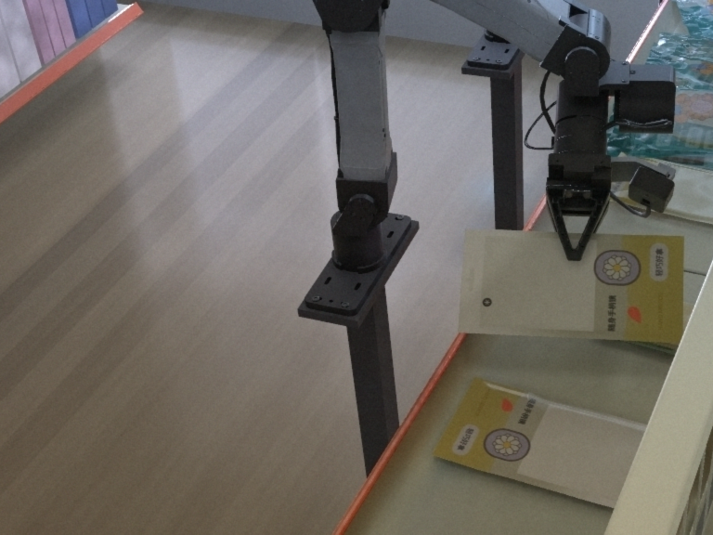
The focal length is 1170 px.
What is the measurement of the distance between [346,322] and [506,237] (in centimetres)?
25.6

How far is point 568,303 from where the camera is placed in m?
1.216

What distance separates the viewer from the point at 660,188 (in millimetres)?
1212

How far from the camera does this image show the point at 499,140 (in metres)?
2.028

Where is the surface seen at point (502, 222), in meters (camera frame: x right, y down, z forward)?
(0.266, -0.082, 2.134)

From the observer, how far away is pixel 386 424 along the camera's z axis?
163.2cm

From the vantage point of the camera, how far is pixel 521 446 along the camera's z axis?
1203 millimetres

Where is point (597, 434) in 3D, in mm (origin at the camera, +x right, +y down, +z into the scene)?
(248, 172, 1204)

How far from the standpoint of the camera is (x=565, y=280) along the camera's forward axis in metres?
1.225

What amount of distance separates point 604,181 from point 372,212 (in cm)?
29.4

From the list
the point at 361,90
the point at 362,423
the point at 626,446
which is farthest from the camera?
the point at 362,423

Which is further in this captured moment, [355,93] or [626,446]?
[355,93]

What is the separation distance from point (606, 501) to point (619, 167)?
353 mm

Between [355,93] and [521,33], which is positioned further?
[355,93]

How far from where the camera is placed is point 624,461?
117.1 centimetres

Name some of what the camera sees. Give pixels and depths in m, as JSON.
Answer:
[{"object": "yellow mirror package", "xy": [510, 270], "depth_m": 1.236}, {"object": "teal packet", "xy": [642, 154], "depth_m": 1.607}]

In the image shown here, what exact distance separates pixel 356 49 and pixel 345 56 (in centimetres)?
1.6

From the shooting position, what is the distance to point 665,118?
124.9cm
